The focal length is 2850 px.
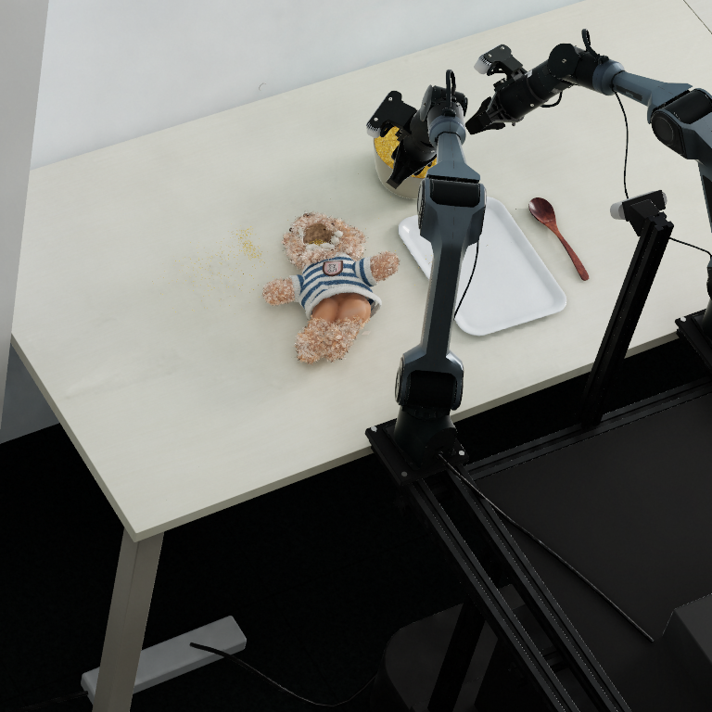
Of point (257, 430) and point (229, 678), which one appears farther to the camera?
point (229, 678)

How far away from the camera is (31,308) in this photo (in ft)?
14.684

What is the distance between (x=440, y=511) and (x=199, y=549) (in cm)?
93.4

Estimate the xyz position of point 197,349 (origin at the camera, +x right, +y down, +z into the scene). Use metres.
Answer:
(-0.249, -0.009, 4.478)

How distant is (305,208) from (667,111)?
0.648 metres

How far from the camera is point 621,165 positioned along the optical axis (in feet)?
16.044

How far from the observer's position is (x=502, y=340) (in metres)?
4.595

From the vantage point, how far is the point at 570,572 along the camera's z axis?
14.194ft

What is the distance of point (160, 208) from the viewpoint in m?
4.653

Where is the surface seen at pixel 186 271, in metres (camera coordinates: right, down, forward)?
(-0.272, -0.136, 4.577)

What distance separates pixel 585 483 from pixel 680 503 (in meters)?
0.152

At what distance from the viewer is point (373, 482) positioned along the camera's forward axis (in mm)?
5320

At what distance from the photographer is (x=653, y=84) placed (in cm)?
449.0

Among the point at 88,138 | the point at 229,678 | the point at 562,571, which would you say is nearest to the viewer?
the point at 562,571

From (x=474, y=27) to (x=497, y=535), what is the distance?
110.8 cm

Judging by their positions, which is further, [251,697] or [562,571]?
[251,697]

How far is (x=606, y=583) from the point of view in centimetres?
432.4
